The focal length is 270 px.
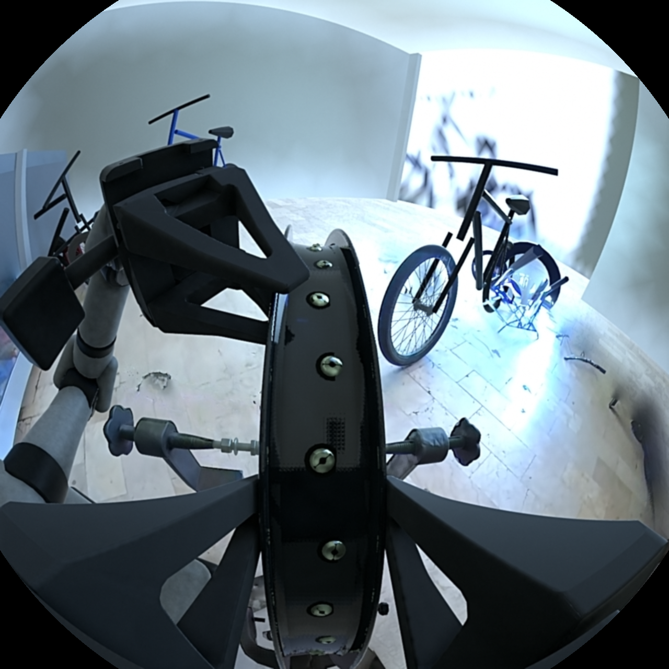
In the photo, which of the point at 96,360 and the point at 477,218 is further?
the point at 477,218

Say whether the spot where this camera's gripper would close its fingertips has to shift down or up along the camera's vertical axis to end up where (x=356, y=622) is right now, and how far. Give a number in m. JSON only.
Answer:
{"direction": "down", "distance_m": 0.068}

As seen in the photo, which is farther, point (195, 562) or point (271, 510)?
point (195, 562)

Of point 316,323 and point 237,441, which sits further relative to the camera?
point 237,441

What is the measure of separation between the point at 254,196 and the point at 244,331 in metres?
0.061

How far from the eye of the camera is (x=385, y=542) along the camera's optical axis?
0.065 meters

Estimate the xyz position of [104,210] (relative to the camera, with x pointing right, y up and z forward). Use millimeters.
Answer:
(-148, 79, 120)

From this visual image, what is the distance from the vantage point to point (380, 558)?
0.206ft

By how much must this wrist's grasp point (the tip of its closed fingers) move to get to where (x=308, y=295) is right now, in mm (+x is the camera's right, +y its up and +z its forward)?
(-8, 70, 42)

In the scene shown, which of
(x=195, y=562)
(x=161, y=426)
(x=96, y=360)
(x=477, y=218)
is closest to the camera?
(x=161, y=426)

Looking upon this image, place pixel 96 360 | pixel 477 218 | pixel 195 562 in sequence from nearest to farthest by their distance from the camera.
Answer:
1. pixel 96 360
2. pixel 195 562
3. pixel 477 218

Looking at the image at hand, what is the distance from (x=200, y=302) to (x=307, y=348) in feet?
0.237

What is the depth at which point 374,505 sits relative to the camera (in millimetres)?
74

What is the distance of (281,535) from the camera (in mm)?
73

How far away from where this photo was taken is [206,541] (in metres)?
0.037

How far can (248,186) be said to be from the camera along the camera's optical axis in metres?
0.111

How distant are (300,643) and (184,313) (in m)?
0.170

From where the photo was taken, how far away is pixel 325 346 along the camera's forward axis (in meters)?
0.106

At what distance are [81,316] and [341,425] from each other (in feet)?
0.473

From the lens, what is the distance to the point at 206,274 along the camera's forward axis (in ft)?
0.448

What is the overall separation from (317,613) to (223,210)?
180 millimetres

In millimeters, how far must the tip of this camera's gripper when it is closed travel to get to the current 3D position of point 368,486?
15

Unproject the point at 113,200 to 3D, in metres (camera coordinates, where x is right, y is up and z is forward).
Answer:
(-0.104, 0.063, 0.088)

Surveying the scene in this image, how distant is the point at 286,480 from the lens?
0.260 feet

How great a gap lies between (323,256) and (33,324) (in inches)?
6.41

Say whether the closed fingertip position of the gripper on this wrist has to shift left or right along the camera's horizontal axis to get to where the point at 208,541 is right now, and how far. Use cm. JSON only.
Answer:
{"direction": "left", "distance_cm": 2.0}

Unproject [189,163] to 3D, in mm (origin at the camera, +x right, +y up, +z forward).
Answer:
(-78, 91, 113)
